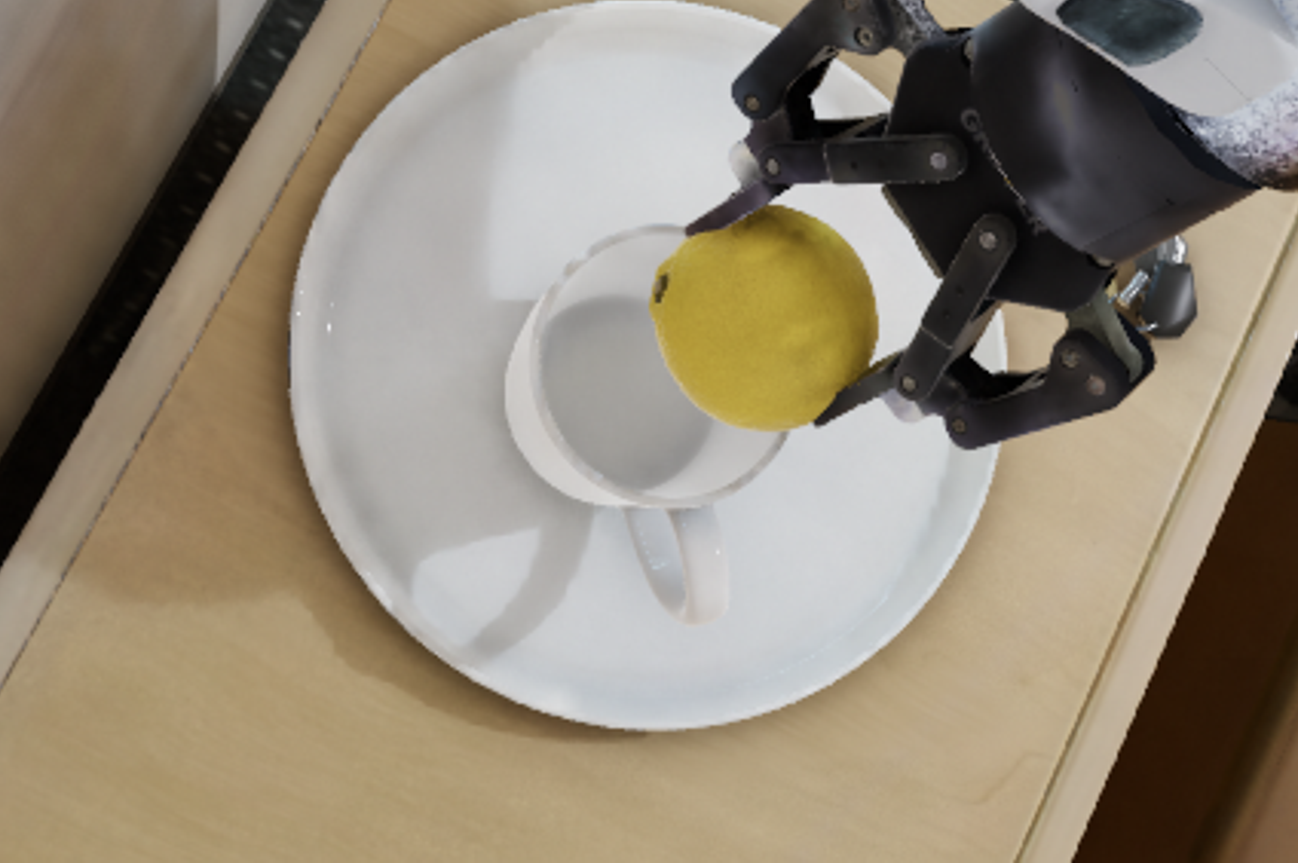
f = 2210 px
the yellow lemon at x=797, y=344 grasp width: 6 cm
